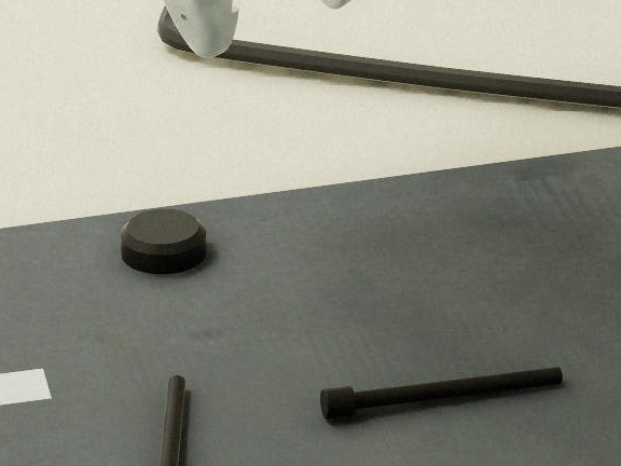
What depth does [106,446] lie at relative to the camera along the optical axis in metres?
0.510

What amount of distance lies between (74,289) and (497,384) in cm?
8.2

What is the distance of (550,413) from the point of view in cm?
51.7

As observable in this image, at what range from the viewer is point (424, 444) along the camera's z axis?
50.9 cm

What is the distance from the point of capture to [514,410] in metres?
0.518

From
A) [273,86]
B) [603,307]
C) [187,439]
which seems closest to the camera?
[187,439]

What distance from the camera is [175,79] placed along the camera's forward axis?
24.95 inches

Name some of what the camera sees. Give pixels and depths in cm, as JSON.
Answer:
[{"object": "black screw", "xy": [335, 401], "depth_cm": 51.3}, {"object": "small black round cap", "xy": [162, 236], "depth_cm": 55.8}]

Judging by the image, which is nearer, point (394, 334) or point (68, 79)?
point (394, 334)

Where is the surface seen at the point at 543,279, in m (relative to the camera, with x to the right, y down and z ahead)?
(0.042, 0.008, 0.555)

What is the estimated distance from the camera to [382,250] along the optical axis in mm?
564

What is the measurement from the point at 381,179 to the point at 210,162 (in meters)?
0.036

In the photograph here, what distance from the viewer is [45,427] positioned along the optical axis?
1.688 ft

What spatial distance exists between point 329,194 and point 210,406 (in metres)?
0.076

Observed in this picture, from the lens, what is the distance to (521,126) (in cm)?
61.4

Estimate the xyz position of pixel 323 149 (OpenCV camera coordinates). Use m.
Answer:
(0.003, -0.016, 0.607)

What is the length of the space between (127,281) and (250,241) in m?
0.026

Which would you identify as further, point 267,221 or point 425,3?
point 425,3
